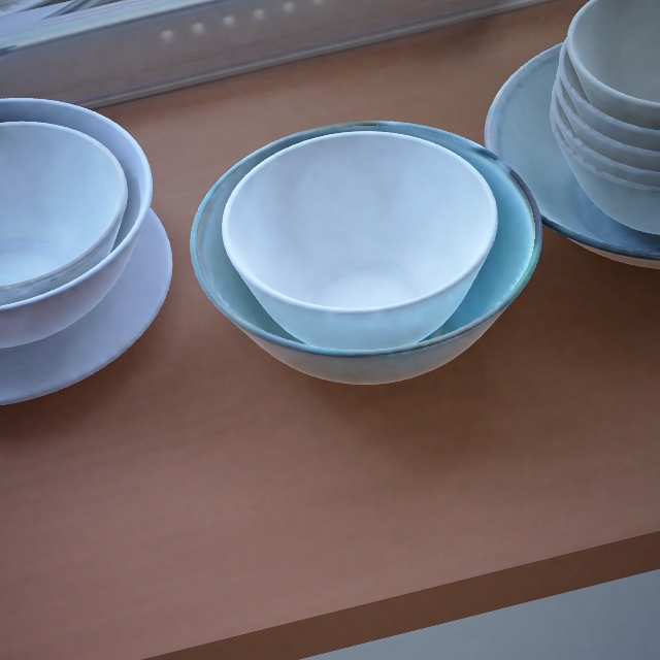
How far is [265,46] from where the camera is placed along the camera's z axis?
101.6 cm

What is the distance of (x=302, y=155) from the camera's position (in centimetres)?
86.6

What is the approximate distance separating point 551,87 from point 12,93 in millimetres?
274

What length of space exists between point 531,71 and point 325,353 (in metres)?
0.220

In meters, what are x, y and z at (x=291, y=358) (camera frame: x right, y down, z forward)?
(-0.016, 0.012, 0.798)

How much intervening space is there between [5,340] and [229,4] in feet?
0.833

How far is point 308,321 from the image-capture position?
80.0 cm

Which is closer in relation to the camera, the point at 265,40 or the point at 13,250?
the point at 13,250

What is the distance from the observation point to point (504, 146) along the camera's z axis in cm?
89.1

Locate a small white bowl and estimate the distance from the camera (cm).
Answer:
[621, 205], 85.9 cm

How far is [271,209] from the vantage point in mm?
863

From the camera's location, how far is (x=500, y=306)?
0.789m

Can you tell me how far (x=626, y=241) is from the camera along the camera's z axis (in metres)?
0.891

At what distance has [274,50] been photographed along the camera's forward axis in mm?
1019

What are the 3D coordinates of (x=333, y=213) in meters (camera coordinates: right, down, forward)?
(0.002, -0.053, 0.881)

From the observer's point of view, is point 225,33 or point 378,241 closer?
point 378,241

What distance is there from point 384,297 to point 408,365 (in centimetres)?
8.0

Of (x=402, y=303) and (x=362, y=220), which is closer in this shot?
(x=402, y=303)
